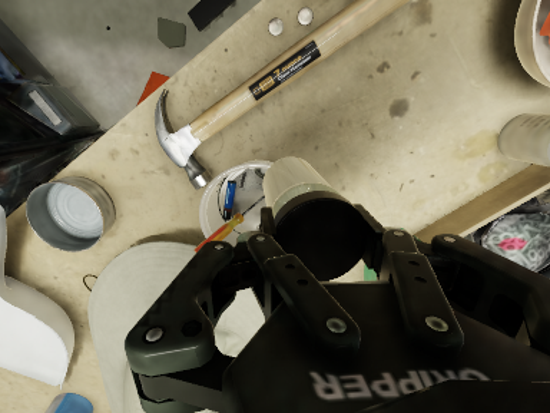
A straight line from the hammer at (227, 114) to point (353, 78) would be 0.136 m long.
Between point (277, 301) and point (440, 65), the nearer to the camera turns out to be point (277, 301).
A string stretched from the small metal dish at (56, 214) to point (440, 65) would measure 0.466 m.
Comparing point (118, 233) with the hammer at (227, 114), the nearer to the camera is the hammer at (227, 114).
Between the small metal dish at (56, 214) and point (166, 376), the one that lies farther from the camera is the small metal dish at (56, 214).
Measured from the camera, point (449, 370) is 0.068 m away.
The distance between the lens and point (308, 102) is 0.294 m.
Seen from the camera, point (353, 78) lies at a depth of 0.290 m.
